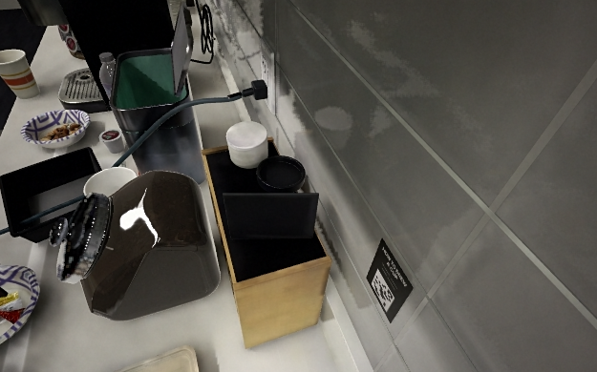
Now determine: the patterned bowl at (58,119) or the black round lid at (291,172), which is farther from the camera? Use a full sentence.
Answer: Between the black round lid at (291,172) and the patterned bowl at (58,119), the one that lies farther from the camera is the patterned bowl.
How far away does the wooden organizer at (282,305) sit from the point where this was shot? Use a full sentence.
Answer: Looking through the camera, the wooden organizer at (282,305) is about 43.6cm away.
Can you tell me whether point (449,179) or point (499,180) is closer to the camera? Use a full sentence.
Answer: Out of point (449,179) and point (499,180), closest to the camera is point (499,180).
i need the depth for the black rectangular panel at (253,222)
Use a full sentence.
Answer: From the lens, the black rectangular panel at (253,222) is about 39.0cm away.
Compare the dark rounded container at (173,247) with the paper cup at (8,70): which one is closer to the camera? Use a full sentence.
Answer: In the depth comparison of the dark rounded container at (173,247) and the paper cup at (8,70), the closer one is the dark rounded container.
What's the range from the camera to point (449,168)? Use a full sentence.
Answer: Seen from the camera, point (449,168) lies at a depth of 19.7cm.
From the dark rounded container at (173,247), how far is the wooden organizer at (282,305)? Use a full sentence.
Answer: Between the dark rounded container at (173,247) and the wooden organizer at (282,305), the distance is 16.4cm.
